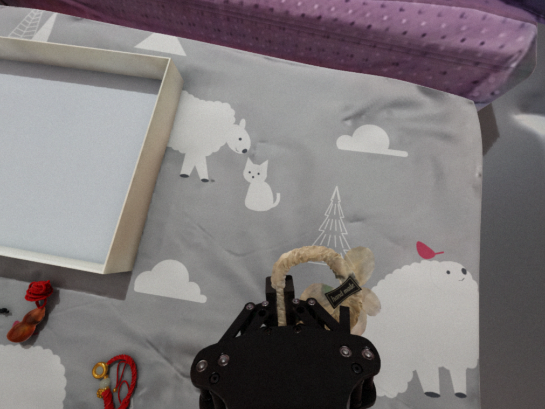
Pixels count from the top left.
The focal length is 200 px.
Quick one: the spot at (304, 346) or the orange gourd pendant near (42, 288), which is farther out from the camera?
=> The orange gourd pendant near (42, 288).
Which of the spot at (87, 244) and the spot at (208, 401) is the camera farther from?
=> The spot at (87, 244).
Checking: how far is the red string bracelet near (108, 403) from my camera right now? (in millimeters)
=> ~190 millimeters.
